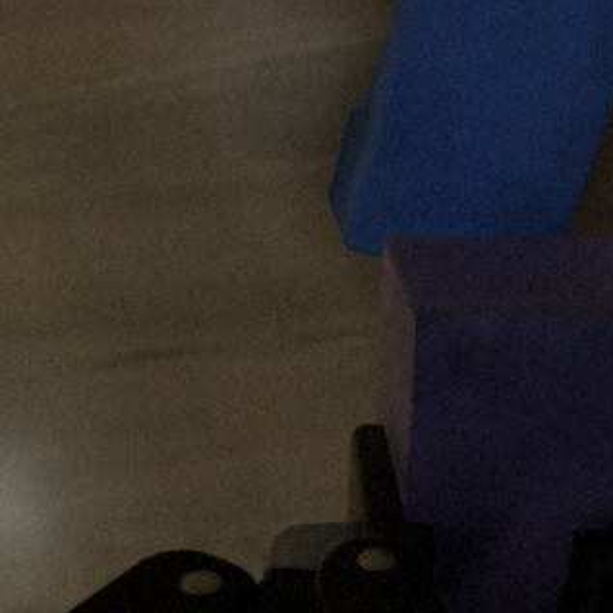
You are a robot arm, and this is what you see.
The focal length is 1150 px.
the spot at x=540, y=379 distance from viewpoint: 12.8 cm
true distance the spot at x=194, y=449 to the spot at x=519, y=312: 14.0 cm
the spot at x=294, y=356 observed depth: 25.0 cm
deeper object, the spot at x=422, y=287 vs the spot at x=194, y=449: The spot at x=194, y=449
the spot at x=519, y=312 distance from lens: 12.7 cm
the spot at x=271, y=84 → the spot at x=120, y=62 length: 3.0 cm
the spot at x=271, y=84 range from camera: 23.0 cm
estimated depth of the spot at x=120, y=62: 22.7 cm
